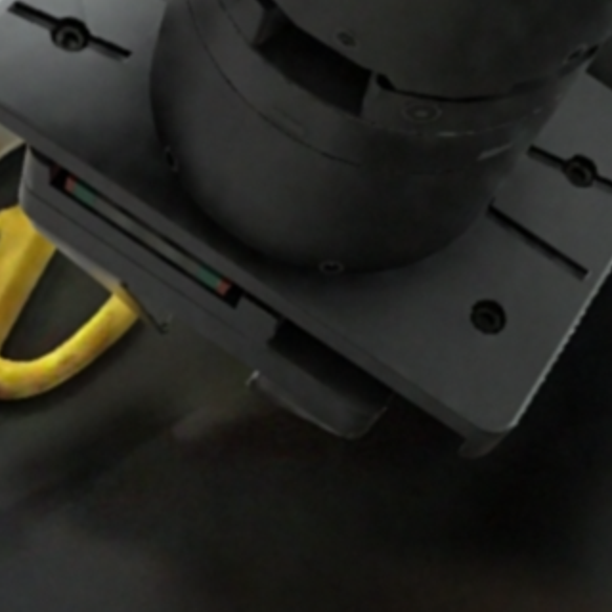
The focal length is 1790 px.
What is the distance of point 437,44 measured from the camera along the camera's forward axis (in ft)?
0.69

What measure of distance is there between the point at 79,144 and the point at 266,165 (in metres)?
0.04

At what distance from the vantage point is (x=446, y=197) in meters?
0.25

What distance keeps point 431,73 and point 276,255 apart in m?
0.06

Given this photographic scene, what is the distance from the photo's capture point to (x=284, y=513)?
40.7 cm

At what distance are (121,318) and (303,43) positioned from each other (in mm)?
214

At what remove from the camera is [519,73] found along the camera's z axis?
0.22 metres

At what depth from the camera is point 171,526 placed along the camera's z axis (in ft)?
1.34

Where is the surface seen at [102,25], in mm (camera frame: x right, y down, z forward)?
(-31, -42, 276)

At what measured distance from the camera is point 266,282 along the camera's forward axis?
266mm

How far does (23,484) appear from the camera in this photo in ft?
1.38

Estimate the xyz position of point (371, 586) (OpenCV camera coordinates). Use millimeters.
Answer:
(15, 62, 393)

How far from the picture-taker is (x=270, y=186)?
24.9 centimetres

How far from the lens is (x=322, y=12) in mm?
212

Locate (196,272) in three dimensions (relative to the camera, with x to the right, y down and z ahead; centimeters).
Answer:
(-1.7, -0.5, 27.5)
